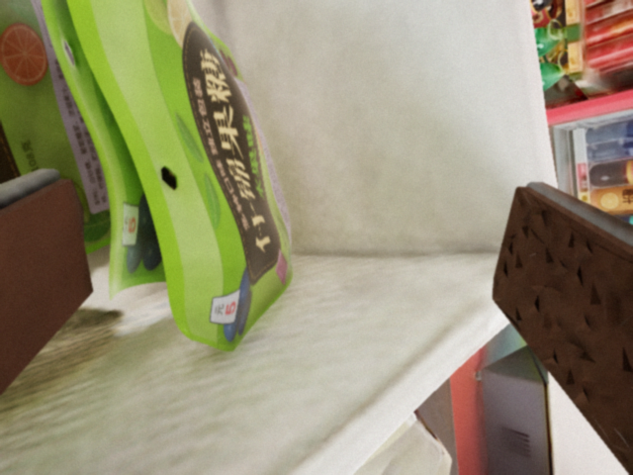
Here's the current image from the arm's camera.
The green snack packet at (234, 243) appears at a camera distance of 131 millimetres.
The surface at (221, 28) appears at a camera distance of 248 millimetres.
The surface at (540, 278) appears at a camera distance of 74 millimetres.
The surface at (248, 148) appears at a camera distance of 162 millimetres.
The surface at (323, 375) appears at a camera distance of 106 millimetres.
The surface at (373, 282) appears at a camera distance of 170 millimetres.
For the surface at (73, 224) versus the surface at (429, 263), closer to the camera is the surface at (73, 224).
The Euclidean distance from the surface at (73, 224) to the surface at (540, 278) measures 86 millimetres.
